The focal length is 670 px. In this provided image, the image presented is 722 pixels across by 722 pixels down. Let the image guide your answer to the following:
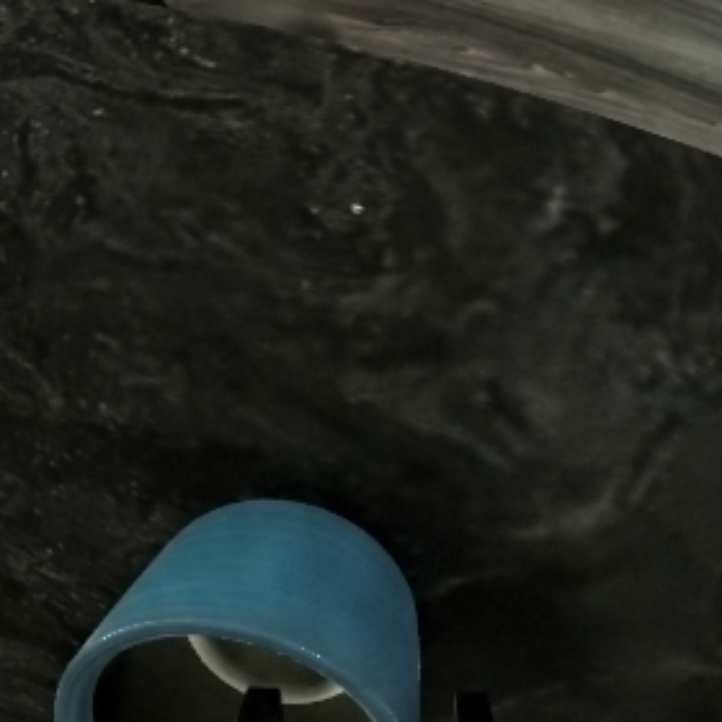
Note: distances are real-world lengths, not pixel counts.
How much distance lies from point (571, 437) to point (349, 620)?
0.095 metres

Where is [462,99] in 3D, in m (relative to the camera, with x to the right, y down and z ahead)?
(0.031, -0.079, 0.189)

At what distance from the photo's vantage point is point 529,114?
18.8cm

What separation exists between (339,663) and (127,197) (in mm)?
151

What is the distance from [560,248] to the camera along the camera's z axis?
0.193 meters

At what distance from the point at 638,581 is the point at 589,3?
3.515 ft

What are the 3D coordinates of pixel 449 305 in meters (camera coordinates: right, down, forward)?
(0.027, -0.016, 0.197)

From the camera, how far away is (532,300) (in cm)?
19.5

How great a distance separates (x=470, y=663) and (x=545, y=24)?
3.464 ft

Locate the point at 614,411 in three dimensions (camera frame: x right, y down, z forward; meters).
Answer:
(0.079, 0.017, 0.197)

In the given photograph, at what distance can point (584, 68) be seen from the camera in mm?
989

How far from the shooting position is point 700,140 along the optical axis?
3.250 ft

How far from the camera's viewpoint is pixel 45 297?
0.671 ft

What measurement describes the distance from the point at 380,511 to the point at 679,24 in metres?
1.132

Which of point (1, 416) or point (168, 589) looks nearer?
point (168, 589)

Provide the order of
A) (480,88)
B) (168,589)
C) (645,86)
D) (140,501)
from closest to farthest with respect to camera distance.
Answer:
(168,589) → (480,88) → (140,501) → (645,86)

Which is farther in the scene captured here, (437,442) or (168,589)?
(437,442)

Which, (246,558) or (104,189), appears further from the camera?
(104,189)

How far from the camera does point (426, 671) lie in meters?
0.211

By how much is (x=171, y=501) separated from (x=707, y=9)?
1.214 m

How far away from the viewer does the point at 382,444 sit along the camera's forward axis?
20.3cm

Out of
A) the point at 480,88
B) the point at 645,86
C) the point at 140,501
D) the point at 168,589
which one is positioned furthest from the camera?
the point at 645,86

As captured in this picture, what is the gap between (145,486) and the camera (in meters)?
0.209
